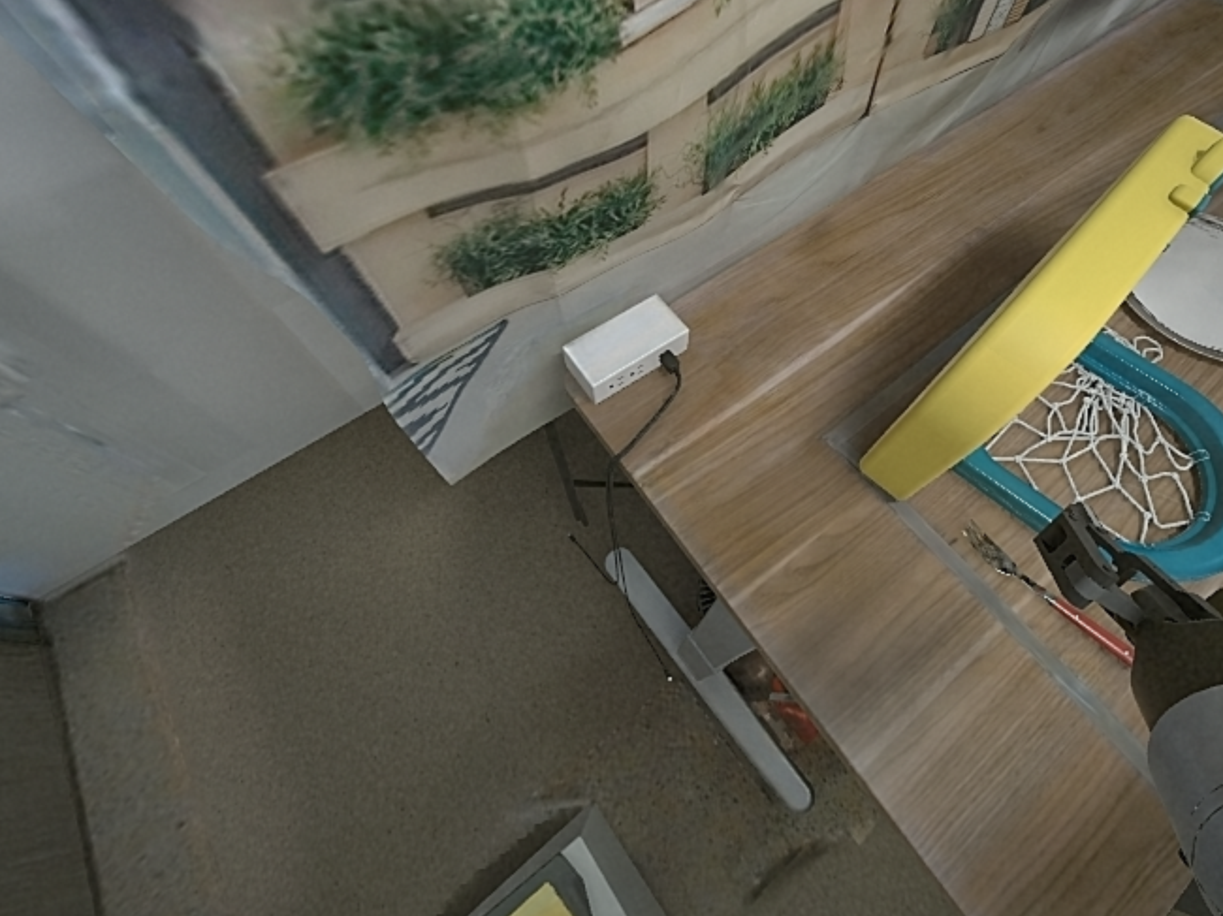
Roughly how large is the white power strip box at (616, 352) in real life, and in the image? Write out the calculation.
Real size ~ 14.5 cm
Edge pixels: (576, 378), (677, 316)
Size in the image = sqrt((677 - 576)**2 + (378 - 316)**2) = 119 px
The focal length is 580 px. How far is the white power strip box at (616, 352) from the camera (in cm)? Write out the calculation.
Distance = focal length * real size / size in the image = 580 * 14.5 / 119 = 70.7 cm
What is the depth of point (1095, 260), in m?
0.460
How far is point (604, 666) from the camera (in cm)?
135.6
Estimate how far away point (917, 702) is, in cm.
55.5
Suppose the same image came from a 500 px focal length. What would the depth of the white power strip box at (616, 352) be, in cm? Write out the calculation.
Distance = focal length * real size / size in the image = 500 * 14.5 / 119 = 60.9 cm
